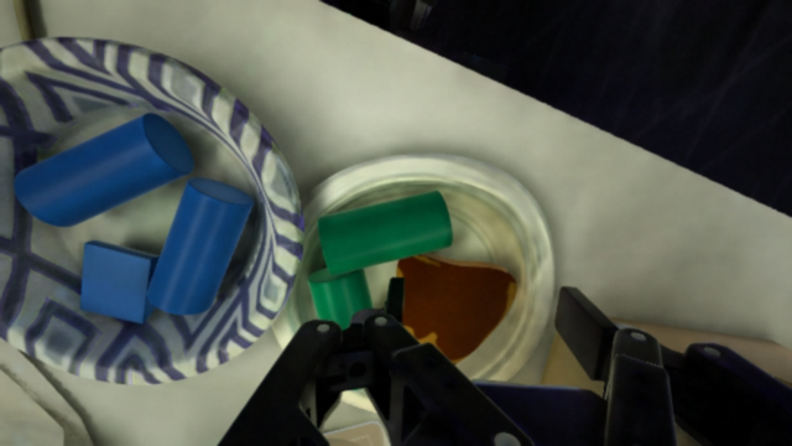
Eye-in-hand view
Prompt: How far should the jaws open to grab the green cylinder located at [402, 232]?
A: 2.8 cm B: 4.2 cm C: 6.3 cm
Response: A

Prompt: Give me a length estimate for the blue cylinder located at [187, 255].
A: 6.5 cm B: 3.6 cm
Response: A

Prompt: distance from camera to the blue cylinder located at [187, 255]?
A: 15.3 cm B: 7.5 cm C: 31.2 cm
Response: A

